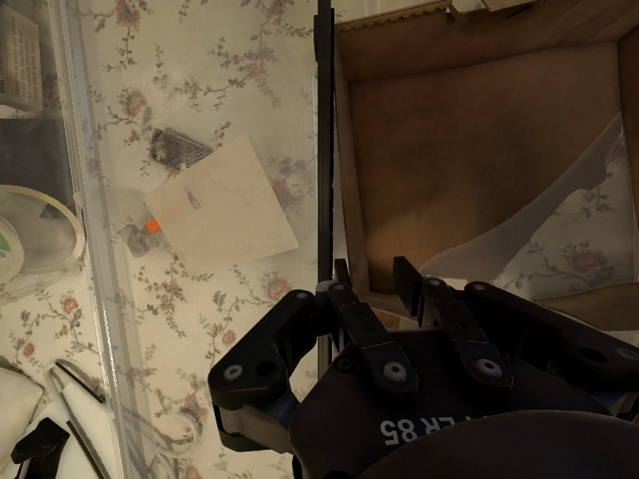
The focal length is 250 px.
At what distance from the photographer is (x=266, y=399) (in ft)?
0.242

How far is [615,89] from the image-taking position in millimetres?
254

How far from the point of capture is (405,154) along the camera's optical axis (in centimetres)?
29.7

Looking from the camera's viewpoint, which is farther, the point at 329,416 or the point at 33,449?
the point at 33,449

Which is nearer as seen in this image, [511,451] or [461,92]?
[511,451]

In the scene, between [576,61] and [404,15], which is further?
[576,61]

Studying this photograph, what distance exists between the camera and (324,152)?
201 millimetres

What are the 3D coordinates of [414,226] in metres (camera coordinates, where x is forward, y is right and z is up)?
(0.303, 0.113, 0.015)

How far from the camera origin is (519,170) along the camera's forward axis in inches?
10.90

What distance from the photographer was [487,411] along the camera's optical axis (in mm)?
65

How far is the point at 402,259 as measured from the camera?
159mm

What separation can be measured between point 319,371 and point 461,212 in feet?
0.755

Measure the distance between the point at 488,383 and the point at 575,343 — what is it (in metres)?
0.042

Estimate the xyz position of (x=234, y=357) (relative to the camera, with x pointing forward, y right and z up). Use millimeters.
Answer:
(83, -28, -39)

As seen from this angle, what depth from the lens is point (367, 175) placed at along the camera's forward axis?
0.307 meters

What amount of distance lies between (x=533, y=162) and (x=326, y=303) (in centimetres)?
29.6

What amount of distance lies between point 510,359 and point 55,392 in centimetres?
61.7
